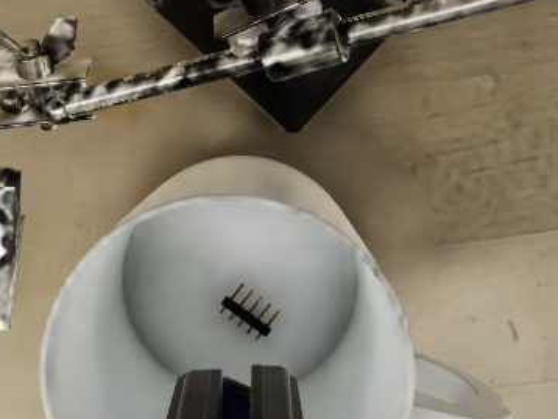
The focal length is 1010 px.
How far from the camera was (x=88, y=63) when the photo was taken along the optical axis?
0.701 feet

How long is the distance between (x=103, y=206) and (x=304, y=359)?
0.07m

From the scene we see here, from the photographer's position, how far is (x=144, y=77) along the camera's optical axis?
203 mm

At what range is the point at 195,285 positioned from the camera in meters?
0.27

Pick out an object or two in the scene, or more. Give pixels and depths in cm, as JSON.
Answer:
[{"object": "small black pin header", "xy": [254, 320], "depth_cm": 26.4}]

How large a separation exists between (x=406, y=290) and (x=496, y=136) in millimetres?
49

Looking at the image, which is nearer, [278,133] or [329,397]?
[329,397]

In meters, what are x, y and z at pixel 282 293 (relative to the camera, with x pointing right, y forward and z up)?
(0.001, 0.266, -0.022)

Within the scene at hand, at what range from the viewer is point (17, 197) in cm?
21.6

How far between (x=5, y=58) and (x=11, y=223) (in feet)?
0.11

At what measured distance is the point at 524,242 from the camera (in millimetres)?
277

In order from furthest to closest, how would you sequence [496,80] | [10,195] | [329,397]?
[496,80] > [329,397] > [10,195]

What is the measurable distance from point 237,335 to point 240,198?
8.7 cm

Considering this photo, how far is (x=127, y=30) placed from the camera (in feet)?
0.87

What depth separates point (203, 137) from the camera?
0.27 metres

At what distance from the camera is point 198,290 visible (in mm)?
266

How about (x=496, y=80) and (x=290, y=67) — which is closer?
(x=290, y=67)

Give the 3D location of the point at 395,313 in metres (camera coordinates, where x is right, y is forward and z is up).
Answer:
(0.023, 0.197, -0.020)
